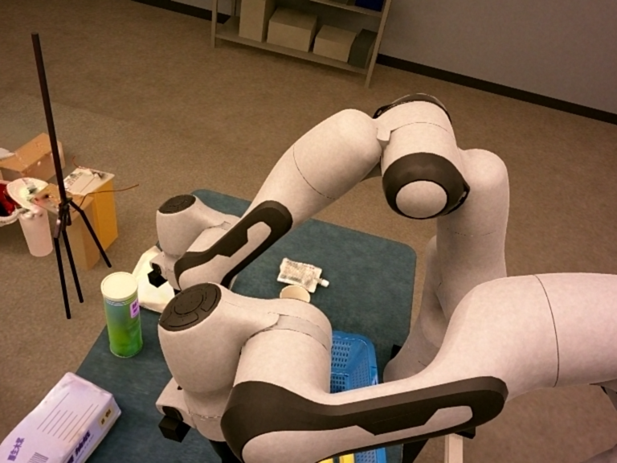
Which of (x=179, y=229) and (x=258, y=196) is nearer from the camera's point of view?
(x=258, y=196)

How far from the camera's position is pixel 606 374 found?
47.8 cm

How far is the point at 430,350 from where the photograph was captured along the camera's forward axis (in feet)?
3.414

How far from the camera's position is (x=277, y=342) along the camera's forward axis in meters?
0.512

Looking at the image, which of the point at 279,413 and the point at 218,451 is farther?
the point at 218,451

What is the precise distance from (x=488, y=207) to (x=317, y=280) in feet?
2.210

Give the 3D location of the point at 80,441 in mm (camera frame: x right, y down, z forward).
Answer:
(-403, 372, 932)

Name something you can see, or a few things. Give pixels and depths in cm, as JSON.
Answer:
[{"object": "white pouch", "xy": [308, 274], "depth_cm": 138.3}, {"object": "green can", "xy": [124, 311], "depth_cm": 104.1}]

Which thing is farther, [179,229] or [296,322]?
[179,229]

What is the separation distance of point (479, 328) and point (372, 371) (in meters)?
0.651

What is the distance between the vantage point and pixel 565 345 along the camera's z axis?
1.537 feet

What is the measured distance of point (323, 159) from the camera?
0.748 m

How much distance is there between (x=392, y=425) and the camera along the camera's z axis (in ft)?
1.507

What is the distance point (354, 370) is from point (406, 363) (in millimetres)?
129

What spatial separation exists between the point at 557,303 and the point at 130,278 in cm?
81.7

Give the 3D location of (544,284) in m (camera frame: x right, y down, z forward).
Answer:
(0.223, 0.050, 0.498)

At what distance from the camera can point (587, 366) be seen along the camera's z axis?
1.548 ft

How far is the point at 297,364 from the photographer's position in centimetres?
49.4
